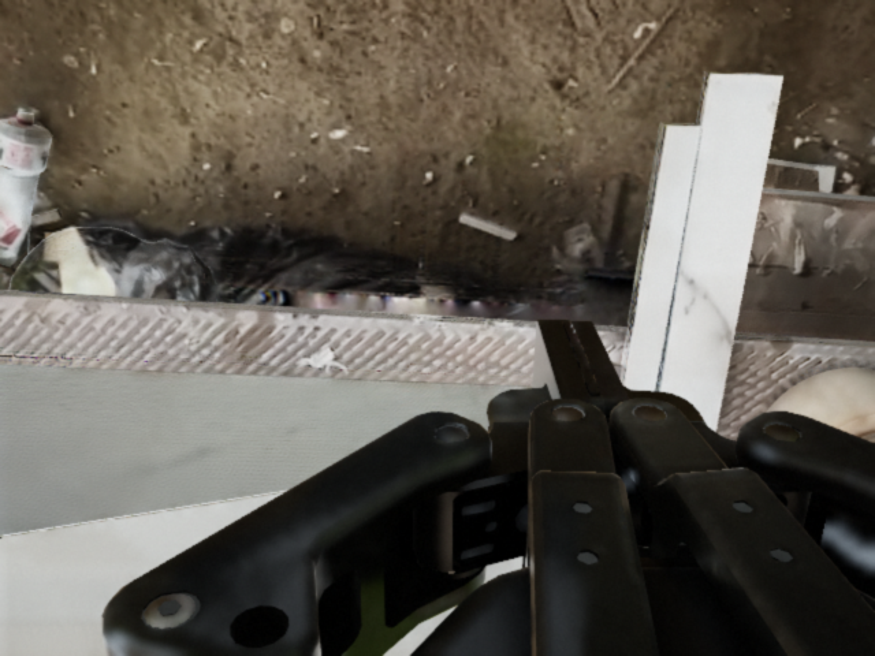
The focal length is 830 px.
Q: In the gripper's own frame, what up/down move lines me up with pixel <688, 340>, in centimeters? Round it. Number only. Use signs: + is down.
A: 12
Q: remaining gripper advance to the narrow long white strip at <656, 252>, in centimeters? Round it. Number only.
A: 27
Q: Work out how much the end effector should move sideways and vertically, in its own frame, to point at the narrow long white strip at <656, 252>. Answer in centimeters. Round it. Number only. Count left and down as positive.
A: [-10, 7]
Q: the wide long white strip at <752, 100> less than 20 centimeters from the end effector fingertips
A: no
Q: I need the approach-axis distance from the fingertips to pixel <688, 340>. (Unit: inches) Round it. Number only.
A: 11
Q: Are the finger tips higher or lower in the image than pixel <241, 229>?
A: lower
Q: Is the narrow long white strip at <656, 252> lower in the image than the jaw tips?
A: no
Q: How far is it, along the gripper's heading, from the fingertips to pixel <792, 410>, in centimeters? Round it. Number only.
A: 26
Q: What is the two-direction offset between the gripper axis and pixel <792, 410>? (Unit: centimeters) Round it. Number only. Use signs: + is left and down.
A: [-18, 16]
